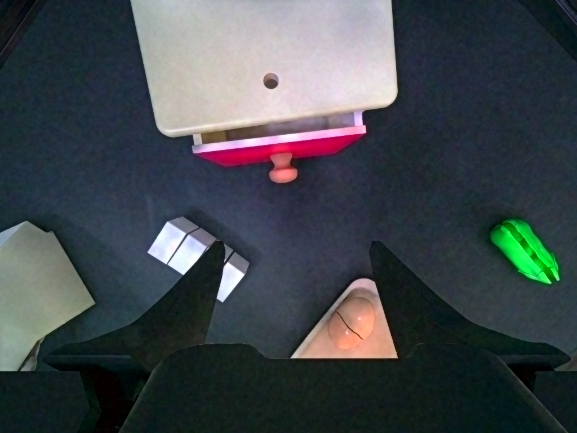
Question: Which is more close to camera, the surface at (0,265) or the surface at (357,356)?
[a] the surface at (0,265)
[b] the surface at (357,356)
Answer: a

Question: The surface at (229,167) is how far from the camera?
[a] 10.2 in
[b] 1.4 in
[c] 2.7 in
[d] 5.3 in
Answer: a

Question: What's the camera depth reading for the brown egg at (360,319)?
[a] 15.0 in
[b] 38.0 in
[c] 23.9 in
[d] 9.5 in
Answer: d

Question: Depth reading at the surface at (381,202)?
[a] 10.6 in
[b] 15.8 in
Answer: a

